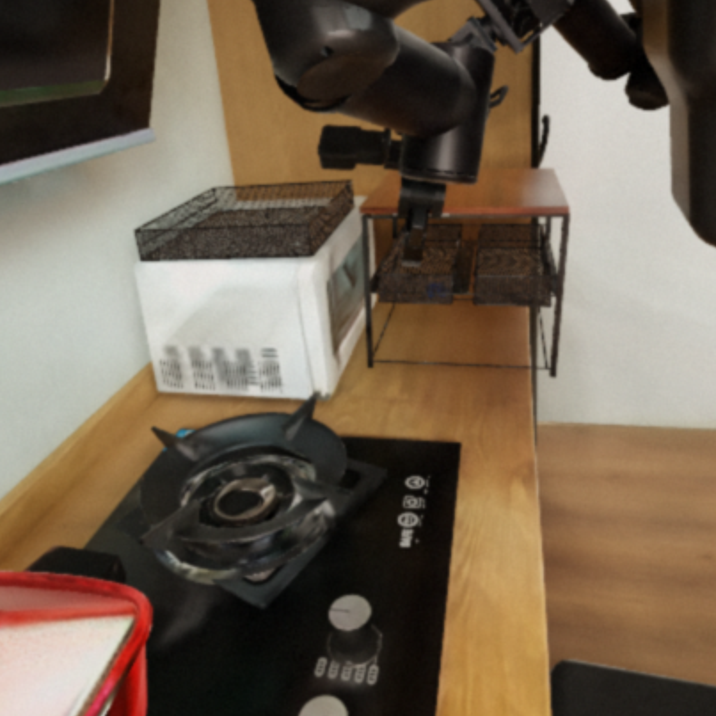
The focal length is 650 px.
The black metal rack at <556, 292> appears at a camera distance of 94.7 centimeters.
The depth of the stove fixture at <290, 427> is 81.6 centimeters.
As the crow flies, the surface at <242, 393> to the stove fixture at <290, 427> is 20.9 centimeters.
